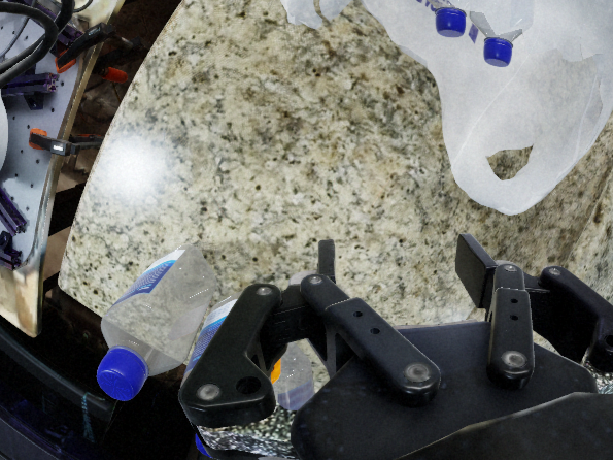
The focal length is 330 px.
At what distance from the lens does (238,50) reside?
11.00 inches

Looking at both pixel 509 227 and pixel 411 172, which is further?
pixel 509 227

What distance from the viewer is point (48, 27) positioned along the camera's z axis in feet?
0.211

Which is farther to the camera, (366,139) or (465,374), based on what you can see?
(366,139)

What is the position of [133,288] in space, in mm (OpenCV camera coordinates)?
(-140, 48, 238)

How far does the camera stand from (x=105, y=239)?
0.322m

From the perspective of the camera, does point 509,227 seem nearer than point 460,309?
Yes

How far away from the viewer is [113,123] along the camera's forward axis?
290 mm

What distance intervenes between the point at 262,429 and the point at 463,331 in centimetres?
6.3

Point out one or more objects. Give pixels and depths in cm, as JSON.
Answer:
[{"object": "clear bottle", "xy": [167, 331], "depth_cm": 20.7}]

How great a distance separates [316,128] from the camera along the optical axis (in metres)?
0.305

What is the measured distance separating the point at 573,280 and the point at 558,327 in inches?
0.90

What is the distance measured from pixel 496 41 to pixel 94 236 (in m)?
0.474

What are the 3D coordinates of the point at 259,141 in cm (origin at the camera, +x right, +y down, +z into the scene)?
(-4.6, -8.4, 30.5)

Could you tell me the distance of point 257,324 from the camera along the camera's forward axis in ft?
0.320

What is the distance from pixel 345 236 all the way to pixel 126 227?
23.7cm

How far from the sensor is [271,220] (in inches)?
12.88

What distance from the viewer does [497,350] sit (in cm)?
6.9
